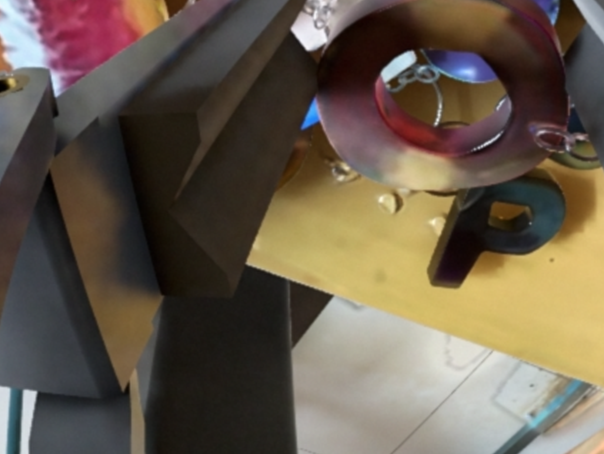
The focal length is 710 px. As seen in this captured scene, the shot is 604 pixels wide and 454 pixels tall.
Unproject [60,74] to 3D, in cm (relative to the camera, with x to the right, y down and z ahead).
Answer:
(-6.4, -3.7, 17.6)

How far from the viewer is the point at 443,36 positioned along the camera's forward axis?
0.105 metres

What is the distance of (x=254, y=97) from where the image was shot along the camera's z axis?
0.092 meters

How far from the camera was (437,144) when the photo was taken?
12.3cm

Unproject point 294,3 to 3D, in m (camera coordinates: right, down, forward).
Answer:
(-0.002, -0.031, 0.098)

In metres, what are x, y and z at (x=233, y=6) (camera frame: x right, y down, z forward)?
(-0.010, -0.029, 0.093)

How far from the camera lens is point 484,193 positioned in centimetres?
21.1

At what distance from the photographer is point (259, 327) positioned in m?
0.797

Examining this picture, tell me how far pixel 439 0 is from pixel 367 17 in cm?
1.1

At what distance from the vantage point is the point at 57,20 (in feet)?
0.542

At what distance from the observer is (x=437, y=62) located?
18.6 cm

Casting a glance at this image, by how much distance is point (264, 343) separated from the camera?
30.75 inches

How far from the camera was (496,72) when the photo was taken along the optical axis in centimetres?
10.7

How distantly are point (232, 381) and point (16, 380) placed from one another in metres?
0.661

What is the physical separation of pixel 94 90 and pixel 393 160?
0.228ft
